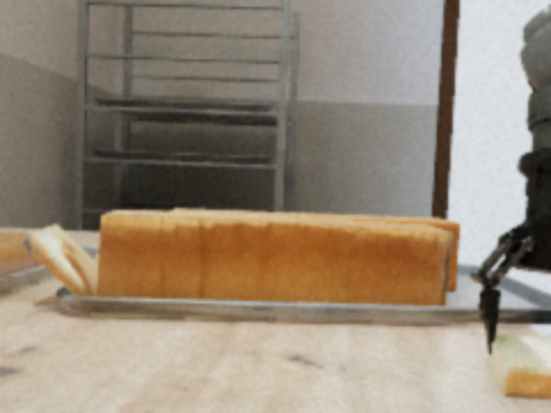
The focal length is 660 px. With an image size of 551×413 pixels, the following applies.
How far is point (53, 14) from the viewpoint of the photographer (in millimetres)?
2163

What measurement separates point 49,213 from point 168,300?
5.086 ft

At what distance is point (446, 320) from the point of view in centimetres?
78.4

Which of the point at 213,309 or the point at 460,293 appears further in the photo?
the point at 460,293

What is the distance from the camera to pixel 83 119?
86.98 inches

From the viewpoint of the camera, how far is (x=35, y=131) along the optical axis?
206.7 centimetres

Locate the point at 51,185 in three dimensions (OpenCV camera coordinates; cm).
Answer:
(-73.4, -6.5, 219.4)

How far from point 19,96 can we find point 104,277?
1.360 m

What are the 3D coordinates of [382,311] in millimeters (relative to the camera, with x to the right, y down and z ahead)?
(129, 126, 778)

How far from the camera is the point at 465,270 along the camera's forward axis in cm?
116.5

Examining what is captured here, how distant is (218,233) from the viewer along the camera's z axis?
785mm

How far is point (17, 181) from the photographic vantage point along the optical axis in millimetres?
1963

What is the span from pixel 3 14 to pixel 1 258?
115.5cm

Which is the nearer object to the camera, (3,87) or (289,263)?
(289,263)

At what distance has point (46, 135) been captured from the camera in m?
2.146

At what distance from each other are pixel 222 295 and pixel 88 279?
0.552 ft
